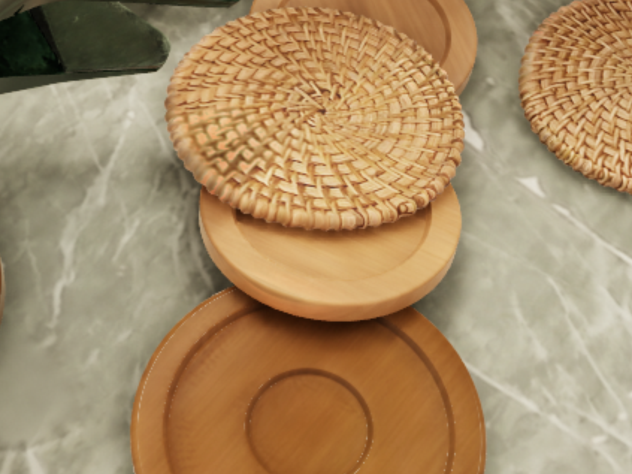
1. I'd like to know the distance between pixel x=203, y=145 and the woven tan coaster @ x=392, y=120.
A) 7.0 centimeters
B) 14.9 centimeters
A
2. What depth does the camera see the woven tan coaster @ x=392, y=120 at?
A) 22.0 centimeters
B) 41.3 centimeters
B
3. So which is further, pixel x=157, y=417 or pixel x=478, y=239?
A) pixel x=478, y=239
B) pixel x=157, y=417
A
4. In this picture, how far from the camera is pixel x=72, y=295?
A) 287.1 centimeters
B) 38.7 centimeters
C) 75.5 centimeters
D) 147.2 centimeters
B
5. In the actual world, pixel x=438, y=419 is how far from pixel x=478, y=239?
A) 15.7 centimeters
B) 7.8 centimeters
B
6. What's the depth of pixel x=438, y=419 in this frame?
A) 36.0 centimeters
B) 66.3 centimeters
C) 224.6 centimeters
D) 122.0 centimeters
A
